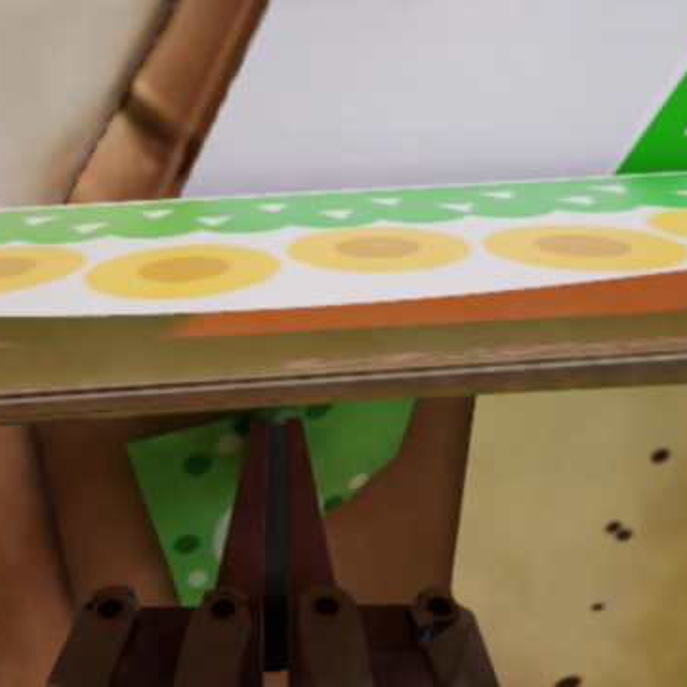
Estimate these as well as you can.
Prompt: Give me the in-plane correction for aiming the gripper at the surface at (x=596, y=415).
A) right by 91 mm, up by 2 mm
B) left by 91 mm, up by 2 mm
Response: A

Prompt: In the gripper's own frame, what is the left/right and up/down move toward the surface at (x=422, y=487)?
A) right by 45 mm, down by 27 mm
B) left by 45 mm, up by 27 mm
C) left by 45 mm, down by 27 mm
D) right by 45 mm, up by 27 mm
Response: A

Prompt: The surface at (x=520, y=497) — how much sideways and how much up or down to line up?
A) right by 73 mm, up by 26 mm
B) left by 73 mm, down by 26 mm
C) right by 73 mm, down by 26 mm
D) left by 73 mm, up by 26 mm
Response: C

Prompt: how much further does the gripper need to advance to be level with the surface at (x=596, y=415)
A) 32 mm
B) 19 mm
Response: B

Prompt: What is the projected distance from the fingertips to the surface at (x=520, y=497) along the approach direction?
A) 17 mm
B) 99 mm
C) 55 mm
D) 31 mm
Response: A

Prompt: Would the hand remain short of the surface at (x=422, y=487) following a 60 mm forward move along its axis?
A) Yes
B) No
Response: B

